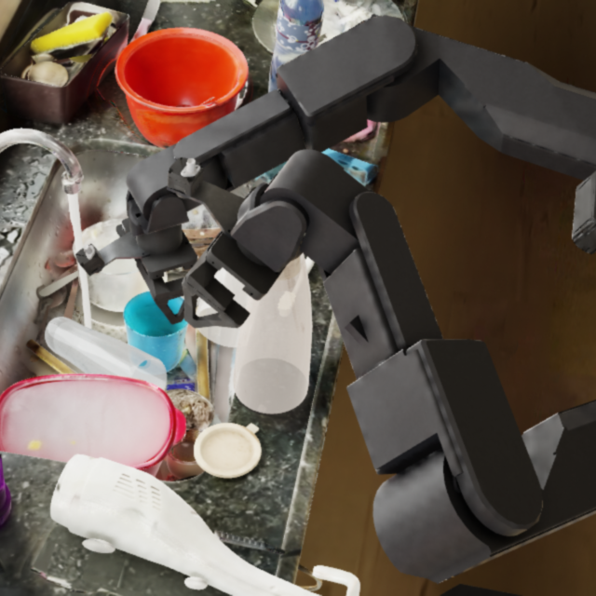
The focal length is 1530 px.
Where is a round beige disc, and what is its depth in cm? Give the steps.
Location: (223, 455)
Endpoints: (193, 450), (260, 450)
Size in pixels = 260 - 193 = 67 px
True size: about 7.7 cm
Depth = focal length * true size / size in pixels = 1530 * 7.7 / 67 = 175.8 cm
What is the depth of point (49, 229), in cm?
215.3
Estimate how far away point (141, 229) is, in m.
1.85
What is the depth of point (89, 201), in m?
2.23
